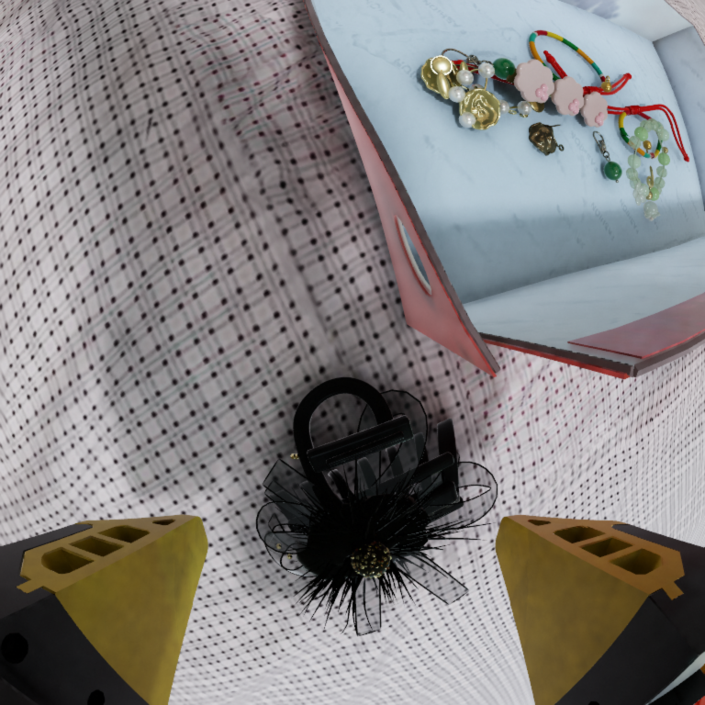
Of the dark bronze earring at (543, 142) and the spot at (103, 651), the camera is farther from the dark bronze earring at (543, 142).
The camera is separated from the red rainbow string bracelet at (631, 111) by 11 centimetres.
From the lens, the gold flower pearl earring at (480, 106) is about 10 centimetres away.
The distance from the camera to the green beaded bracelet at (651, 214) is 13 centimetres.
